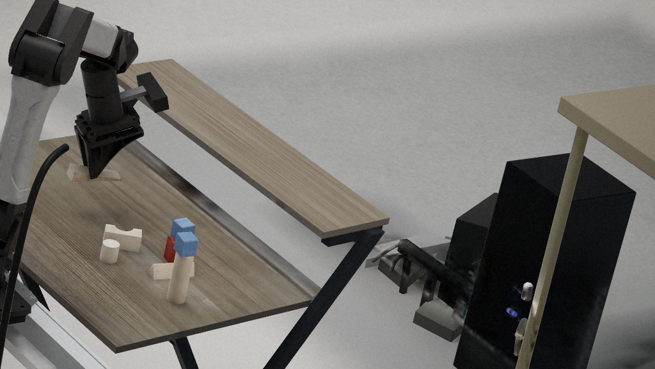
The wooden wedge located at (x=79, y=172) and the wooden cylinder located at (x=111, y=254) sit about 18 cm from each other.
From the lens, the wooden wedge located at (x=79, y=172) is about 432 cm away.
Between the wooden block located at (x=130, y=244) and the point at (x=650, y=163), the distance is 100 cm.
